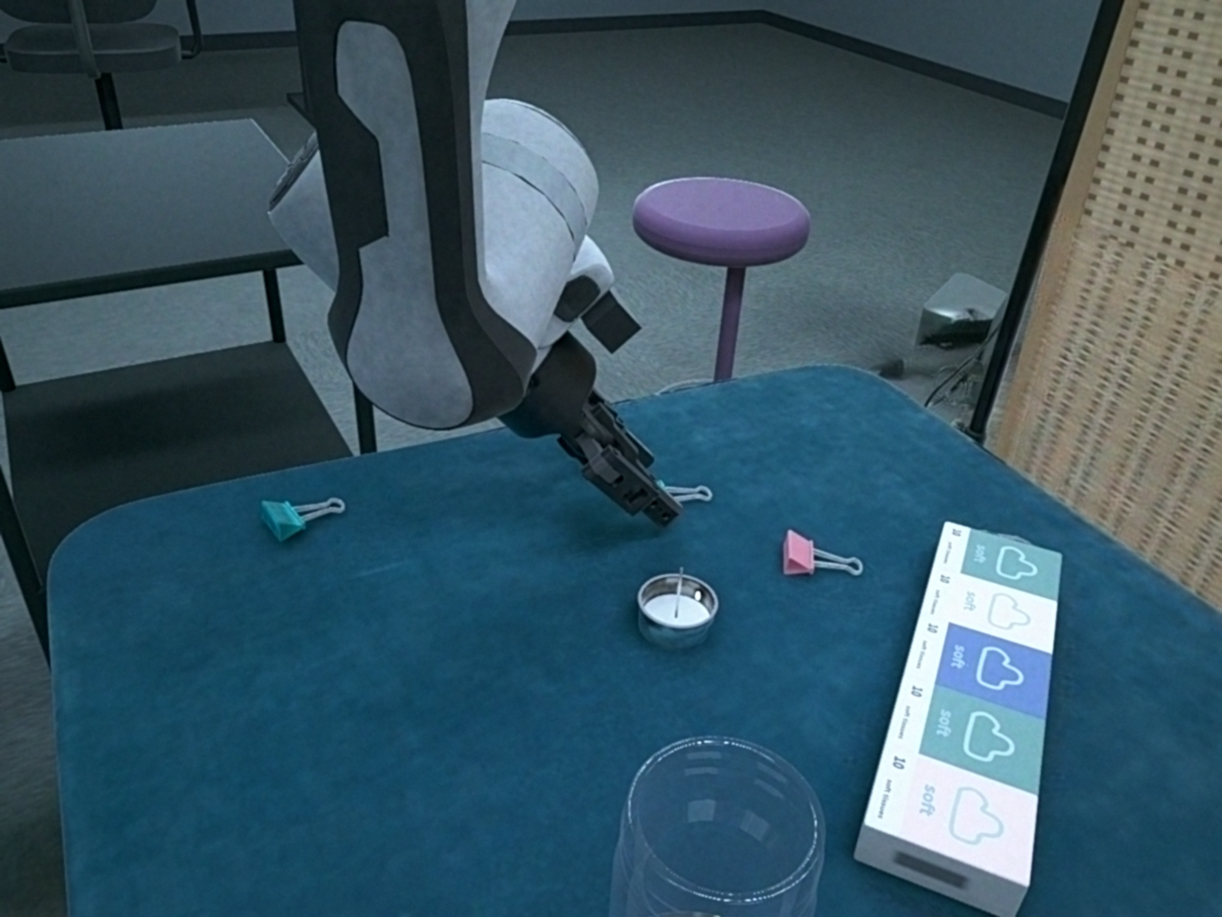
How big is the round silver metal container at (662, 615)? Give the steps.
Actual size ≈ 4.9 cm
Opposite edges: (638, 609), (716, 609)
Size in pixels = 716 - 638 = 78 px
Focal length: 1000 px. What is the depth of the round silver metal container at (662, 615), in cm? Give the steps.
Distance from the camera = focal length * actual size / size in pixels = 1000 * 4.9 / 78 = 62.8 cm
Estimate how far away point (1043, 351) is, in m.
1.311
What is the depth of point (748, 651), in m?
0.633
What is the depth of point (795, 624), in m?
0.657
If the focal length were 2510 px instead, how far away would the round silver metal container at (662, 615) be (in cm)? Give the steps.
Distance from the camera = focal length * actual size / size in pixels = 2510 * 4.9 / 78 = 157.7 cm
